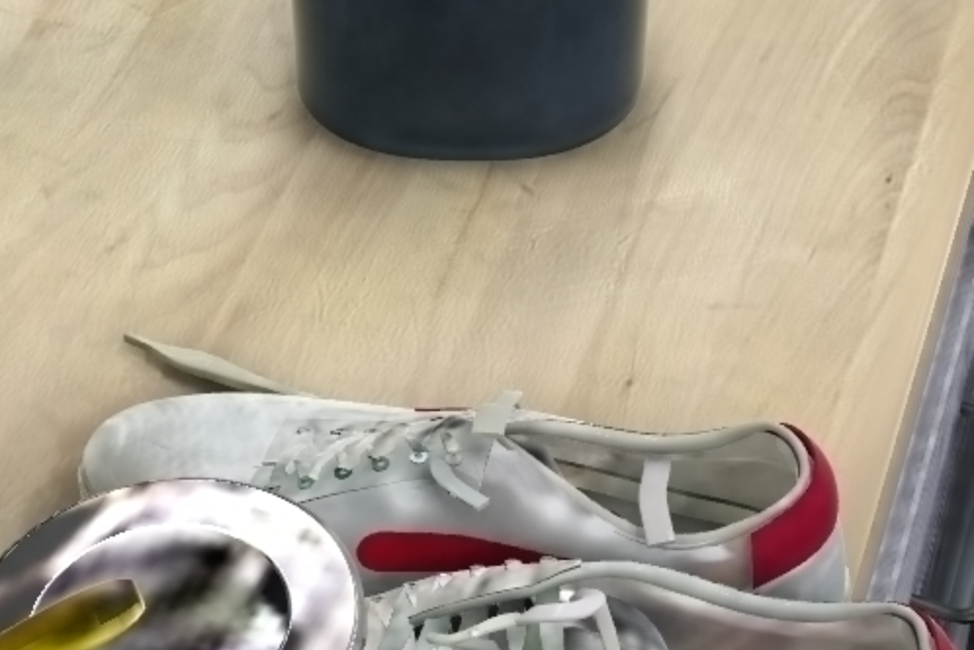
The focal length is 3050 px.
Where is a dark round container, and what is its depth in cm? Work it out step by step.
Location: (394, 44)
Endpoints: (291, 21), (647, 19)
Size in pixels = √((647 - 291)² + (21 - 19)²) = 356 px
Physical size ≈ 12.8 cm
Distance = focal length × physical size / size in pixels = 3050 × 12.8 / 356 = 109.7 cm
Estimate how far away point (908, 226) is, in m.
1.072
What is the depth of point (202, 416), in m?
0.952
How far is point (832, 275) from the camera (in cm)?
105.2
